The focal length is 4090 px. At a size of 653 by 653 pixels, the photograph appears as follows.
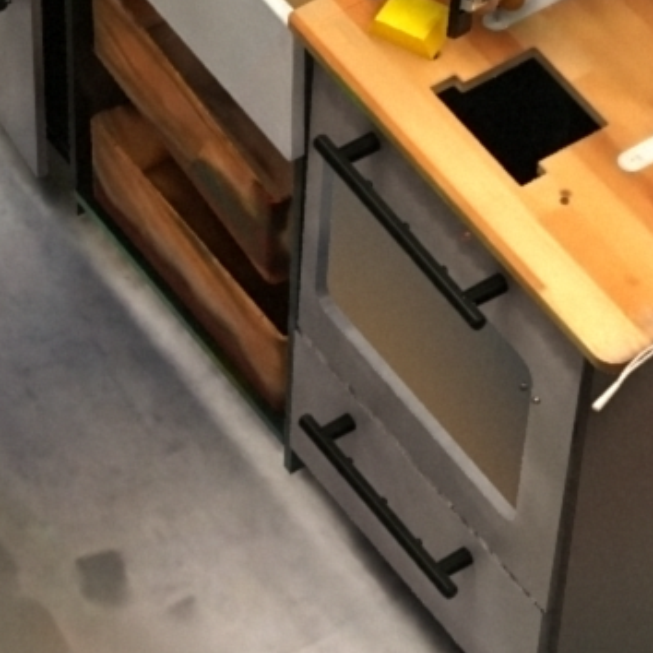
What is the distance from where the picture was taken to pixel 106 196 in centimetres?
357.4

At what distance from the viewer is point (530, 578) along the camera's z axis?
3.142 m

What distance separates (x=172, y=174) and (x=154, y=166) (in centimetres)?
1.8

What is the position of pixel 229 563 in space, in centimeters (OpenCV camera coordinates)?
(-8.1, 19.8, 342.0)

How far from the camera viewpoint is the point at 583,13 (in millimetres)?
3032

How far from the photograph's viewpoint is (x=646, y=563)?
3172 millimetres

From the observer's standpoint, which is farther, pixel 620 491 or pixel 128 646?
pixel 128 646

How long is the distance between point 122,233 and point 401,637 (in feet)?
1.512

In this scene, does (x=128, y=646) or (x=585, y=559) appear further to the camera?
(x=128, y=646)

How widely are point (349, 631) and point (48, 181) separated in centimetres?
54.7

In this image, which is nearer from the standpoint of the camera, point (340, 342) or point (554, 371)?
point (554, 371)

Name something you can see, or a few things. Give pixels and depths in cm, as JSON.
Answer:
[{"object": "black drawer handle", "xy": [451, 585], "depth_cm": 319.6}, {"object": "yellow block", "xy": [419, 13], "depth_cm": 300.1}]

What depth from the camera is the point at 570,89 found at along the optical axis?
2.993 metres

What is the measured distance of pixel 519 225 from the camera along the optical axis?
2905 millimetres

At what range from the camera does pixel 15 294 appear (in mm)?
3589

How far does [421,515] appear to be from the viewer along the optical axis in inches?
128.53

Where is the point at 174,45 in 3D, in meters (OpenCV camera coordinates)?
(-0.129, -0.238, 3.465)

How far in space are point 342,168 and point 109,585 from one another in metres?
0.550
